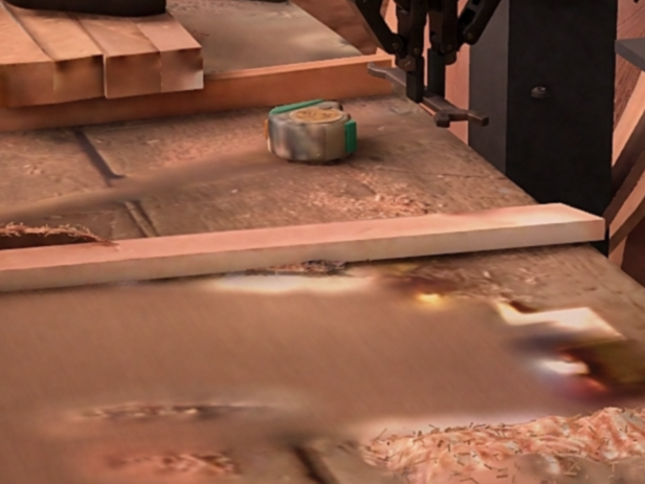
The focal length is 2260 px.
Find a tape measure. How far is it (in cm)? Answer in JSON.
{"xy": [318, 131], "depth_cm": 177.4}
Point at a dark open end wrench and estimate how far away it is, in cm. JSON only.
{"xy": [447, 114], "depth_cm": 173.0}
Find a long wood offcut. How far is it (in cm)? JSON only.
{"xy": [193, 248], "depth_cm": 155.6}
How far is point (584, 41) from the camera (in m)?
2.591
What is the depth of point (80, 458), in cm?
128.1
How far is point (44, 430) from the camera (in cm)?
131.6
